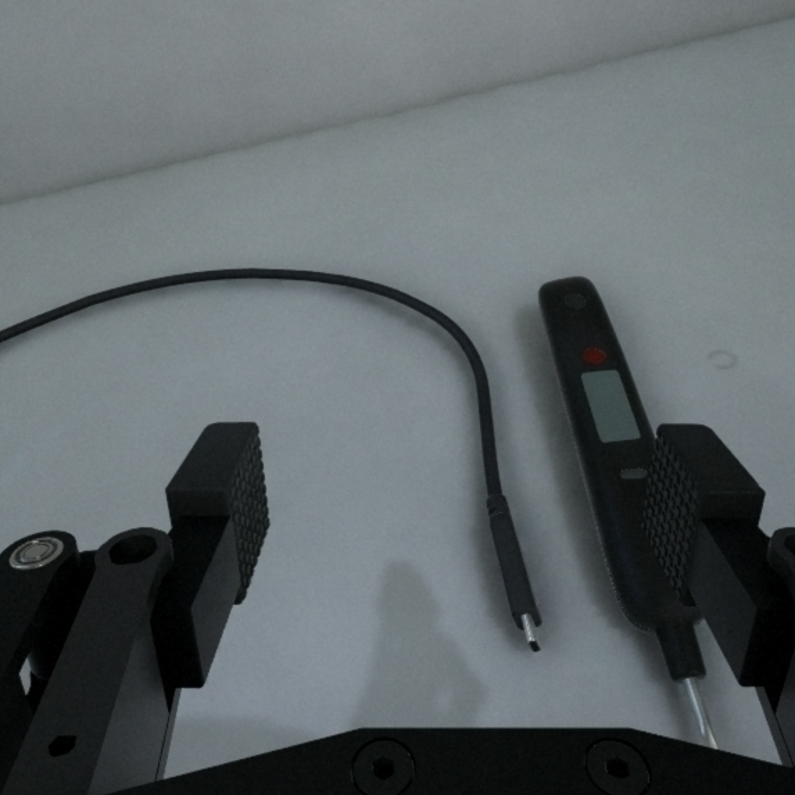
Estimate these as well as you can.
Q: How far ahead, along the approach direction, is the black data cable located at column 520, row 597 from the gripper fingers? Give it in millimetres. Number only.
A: 49
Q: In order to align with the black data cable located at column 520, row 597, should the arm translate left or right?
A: right
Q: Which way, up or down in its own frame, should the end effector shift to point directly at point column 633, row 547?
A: down
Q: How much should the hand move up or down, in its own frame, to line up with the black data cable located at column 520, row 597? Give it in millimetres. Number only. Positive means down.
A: 67
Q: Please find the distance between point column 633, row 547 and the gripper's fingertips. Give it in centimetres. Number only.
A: 9.4
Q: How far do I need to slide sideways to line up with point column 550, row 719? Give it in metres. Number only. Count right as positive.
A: 0.026
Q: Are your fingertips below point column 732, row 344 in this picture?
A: yes
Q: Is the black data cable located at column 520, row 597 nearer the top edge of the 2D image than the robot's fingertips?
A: no
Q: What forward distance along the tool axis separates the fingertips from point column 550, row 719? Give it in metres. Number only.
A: 0.031
